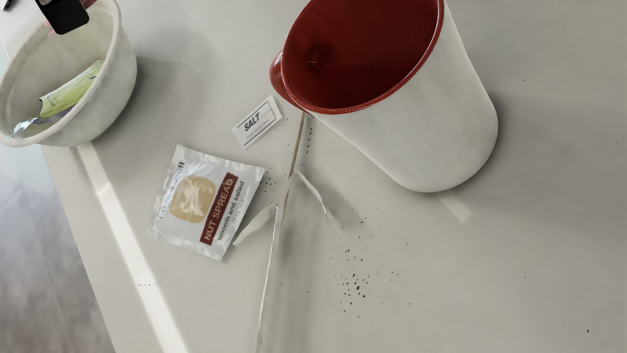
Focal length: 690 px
Report the depth value at the salt packet at <270, 114>. Answer in cm. Number only.
50.1
If I'm looking through this camera, how far away is point <196, 141> (cm)? Number only.
53.5
Point <349, 349> — depth (cm)? Number only.
38.7
depth of the torn white paper wrapper at <251, 228>
Answer in cm. Number only.
44.4
How far is point <205, 16> to the white packet at <214, 190> (cm)? Number only.
19.2
